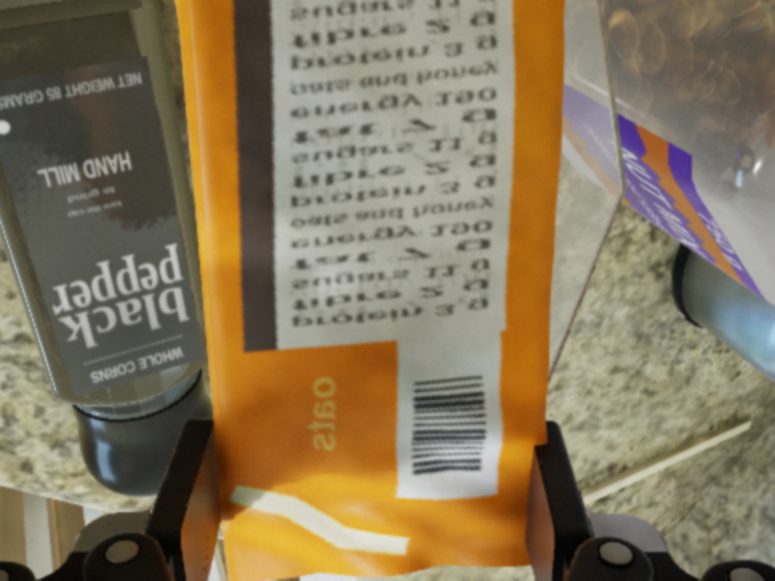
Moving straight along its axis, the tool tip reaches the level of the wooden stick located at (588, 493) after 26.3 centimeters.
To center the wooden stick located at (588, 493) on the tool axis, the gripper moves 13.0 centimeters right and 21.9 centimeters down.
